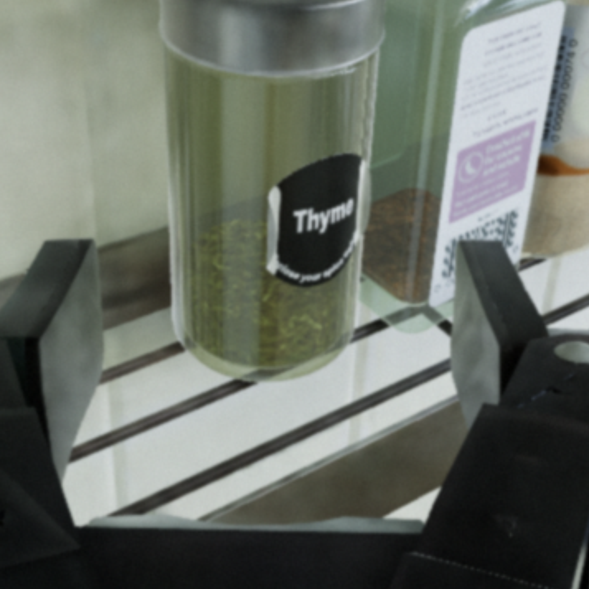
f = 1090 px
measured depth of the thyme jar @ x=266, y=50:
0.193 meters
depth of the spot at x=111, y=414:
0.297 meters
farther target (the spot at x=291, y=537, the spot at x=441, y=246):
The spot at x=441, y=246
farther one between the spot at x=482, y=414 and the spot at x=48, y=322:
The spot at x=48, y=322
